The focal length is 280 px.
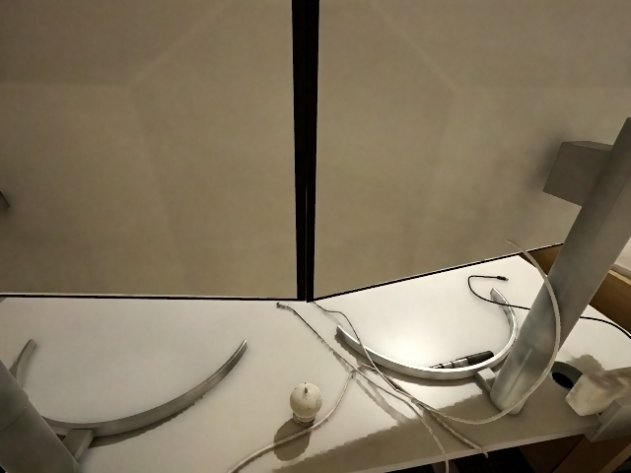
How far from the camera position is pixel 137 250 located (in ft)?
1.008

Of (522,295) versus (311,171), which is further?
(522,295)

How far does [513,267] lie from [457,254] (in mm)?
548

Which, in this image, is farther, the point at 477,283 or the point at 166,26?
the point at 477,283

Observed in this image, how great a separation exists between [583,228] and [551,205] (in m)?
0.107

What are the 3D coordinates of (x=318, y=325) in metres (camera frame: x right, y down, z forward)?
(0.007, 0.188, 0.601)

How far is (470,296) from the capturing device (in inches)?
27.19

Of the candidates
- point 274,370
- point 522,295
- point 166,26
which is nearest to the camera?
point 166,26

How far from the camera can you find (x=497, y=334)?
0.587m

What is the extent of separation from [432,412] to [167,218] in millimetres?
468

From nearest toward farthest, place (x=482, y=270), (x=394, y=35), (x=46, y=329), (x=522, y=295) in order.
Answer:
(x=394, y=35) → (x=46, y=329) → (x=522, y=295) → (x=482, y=270)

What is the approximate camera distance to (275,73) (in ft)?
0.804

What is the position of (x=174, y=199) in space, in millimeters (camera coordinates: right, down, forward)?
(-139, -36, 279)

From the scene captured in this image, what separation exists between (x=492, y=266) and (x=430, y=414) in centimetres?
51.6

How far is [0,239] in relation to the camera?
299mm

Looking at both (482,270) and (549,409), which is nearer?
(549,409)

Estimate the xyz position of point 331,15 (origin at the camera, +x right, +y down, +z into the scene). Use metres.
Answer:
(0.013, -0.178, 0.229)

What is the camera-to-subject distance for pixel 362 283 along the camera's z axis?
0.381 meters

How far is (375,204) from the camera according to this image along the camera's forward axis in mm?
321

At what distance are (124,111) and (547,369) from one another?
0.533m

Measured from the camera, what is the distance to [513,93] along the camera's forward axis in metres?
0.287

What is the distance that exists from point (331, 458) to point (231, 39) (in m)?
0.498

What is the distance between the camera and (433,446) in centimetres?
40.6
